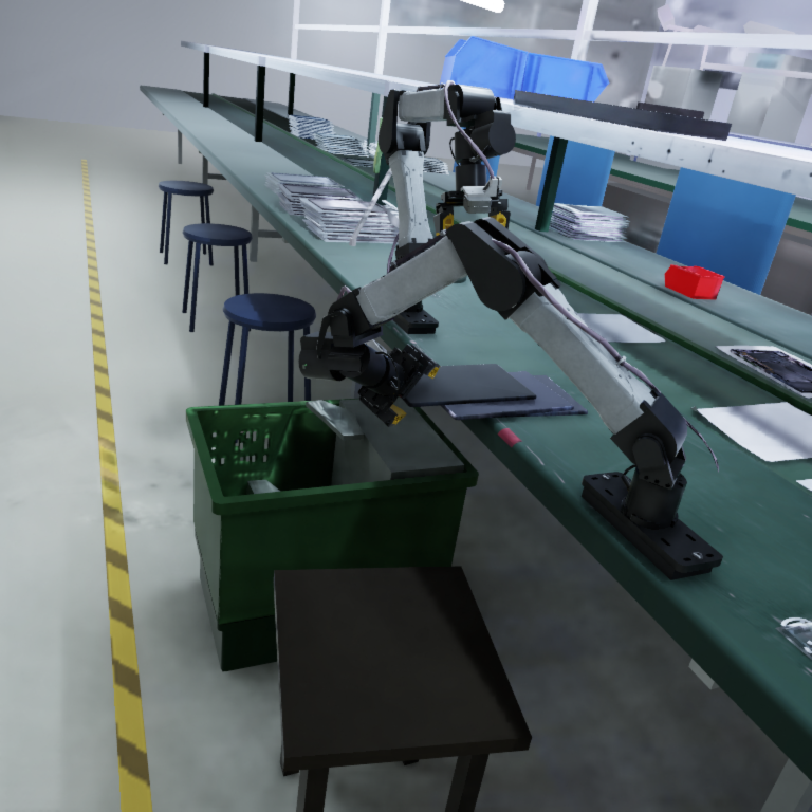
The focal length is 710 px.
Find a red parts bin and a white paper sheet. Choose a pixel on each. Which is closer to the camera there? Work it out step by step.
Red parts bin: pixel (687, 282), depth: about 214.2 cm
White paper sheet: pixel (776, 432), depth: about 128.5 cm
Depths: 128.5 < 214.2
Answer: white paper sheet
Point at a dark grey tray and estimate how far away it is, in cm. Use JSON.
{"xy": [633, 120], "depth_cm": 139.8}
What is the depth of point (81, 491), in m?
2.038
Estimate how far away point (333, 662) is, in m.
1.028
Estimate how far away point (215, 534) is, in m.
1.411
